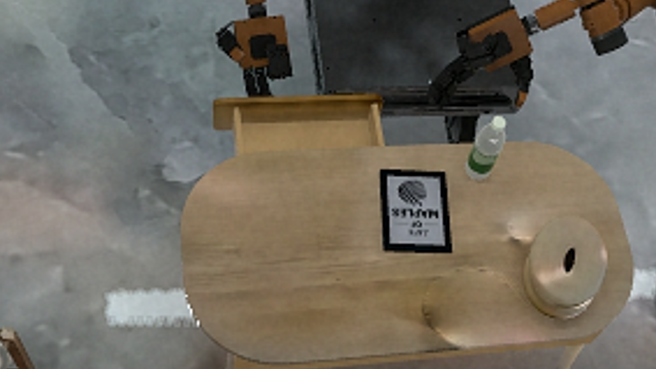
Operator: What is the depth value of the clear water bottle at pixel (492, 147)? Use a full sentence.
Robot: The clear water bottle at pixel (492, 147) has a depth from the camera of 7 ft.
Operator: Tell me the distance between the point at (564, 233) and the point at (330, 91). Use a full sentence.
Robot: The point at (564, 233) and the point at (330, 91) sit about 2 ft from each other.
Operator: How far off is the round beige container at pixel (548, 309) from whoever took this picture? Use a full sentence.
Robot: In this image, the depth of the round beige container at pixel (548, 309) is roughly 7 ft.
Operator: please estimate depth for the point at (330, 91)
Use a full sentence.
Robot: The estimated depth of the point at (330, 91) from the camera is 8 ft.
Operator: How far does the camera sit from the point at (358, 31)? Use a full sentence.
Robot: From where the picture was taken, the point at (358, 31) is about 8 ft away.
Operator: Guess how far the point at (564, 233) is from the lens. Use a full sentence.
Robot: From the viewpoint of this photo, the point at (564, 233) is 7 ft away.
